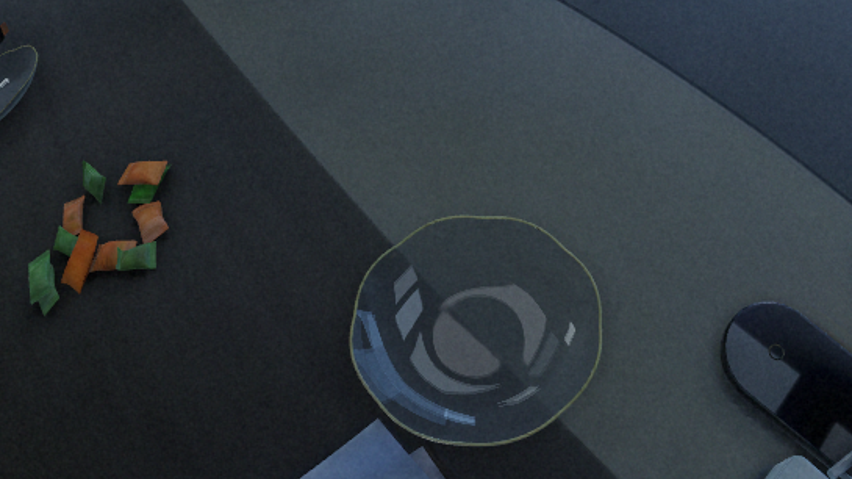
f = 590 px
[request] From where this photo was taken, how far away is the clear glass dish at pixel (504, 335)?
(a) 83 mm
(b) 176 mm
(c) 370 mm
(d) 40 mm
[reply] c
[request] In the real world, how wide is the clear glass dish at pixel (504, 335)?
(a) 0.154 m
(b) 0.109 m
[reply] a
